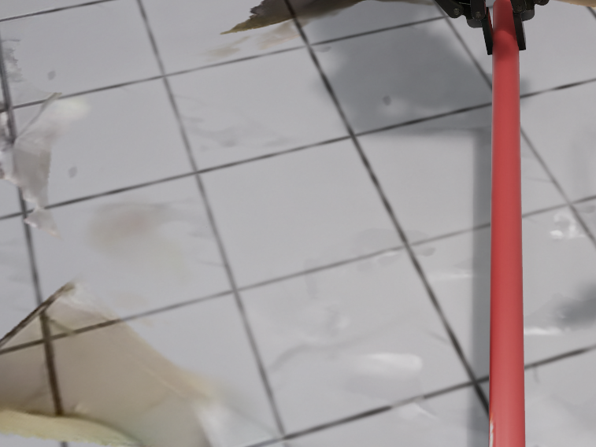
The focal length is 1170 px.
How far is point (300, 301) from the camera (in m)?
0.938
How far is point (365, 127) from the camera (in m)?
1.095
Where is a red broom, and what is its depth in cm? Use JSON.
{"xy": [512, 382], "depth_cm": 75.8}
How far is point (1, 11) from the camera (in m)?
1.234
